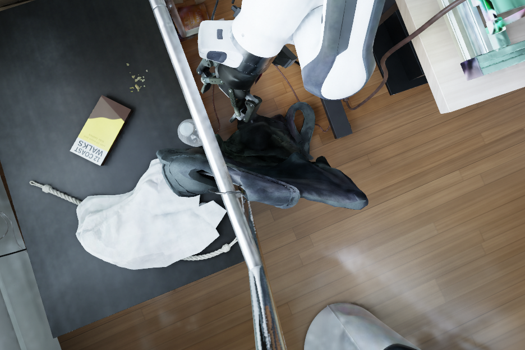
> Do you know how wide the book is?
approximately 9.4 centimetres
> Looking at this picture, how long is the book?
approximately 17.2 centimetres
